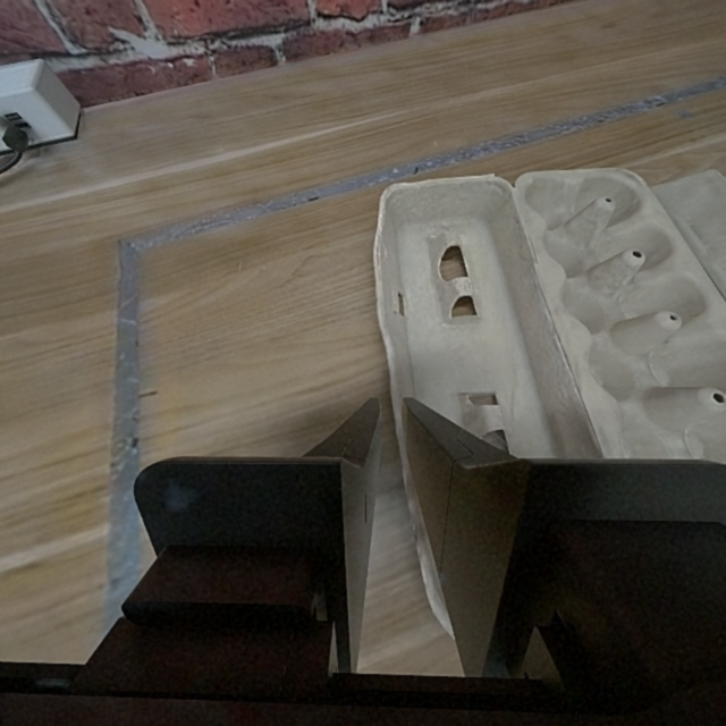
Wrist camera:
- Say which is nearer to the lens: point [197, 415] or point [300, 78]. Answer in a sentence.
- Point [197, 415] is in front.
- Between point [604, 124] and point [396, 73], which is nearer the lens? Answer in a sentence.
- Point [604, 124] is nearer.
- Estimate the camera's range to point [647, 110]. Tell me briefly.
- Somewhere near 300 mm.
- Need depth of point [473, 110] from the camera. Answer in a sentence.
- That's 311 mm.
